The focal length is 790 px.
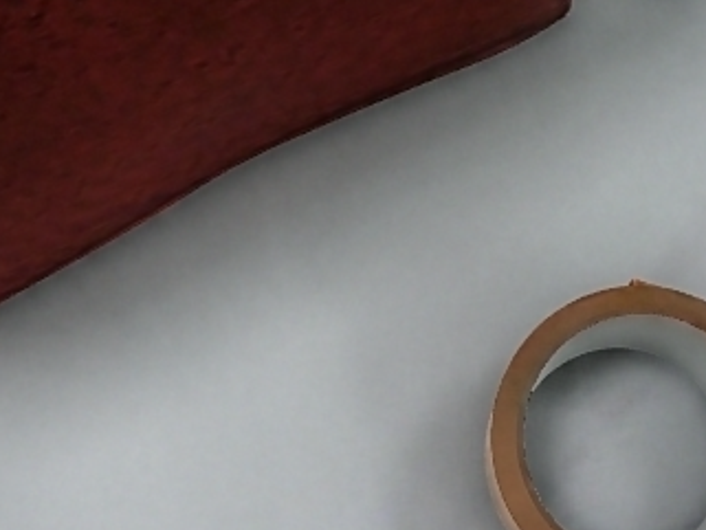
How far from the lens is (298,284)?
288mm

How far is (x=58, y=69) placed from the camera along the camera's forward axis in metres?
0.210

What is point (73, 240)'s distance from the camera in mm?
290

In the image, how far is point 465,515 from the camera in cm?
25.1

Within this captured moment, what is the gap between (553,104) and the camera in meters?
0.305

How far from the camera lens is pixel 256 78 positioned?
0.264 m

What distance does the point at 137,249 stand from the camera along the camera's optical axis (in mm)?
302

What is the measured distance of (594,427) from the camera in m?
0.257

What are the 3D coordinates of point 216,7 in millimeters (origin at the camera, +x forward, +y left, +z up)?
(221, 41, 76)

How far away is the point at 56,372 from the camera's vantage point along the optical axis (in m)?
0.286
